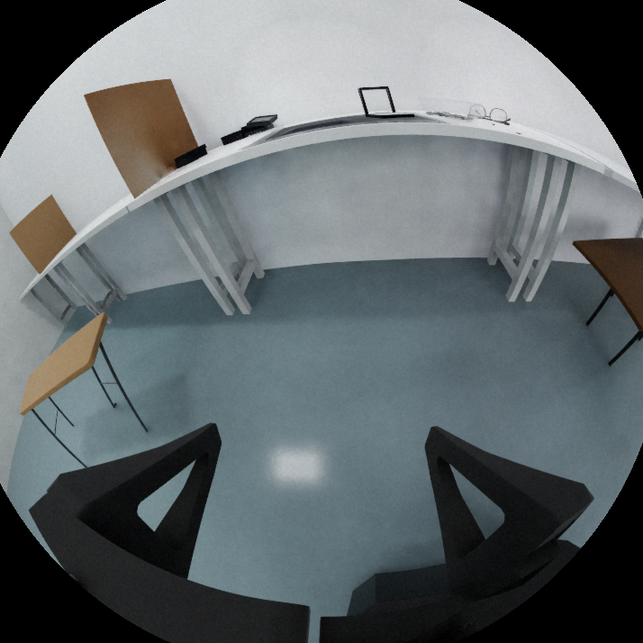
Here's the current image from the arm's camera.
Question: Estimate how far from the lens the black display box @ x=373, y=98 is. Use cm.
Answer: approximately 44.6 cm

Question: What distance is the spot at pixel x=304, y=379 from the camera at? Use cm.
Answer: approximately 88.9 cm

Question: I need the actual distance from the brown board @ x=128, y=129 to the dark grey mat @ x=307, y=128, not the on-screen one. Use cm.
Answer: approximately 60.0 cm

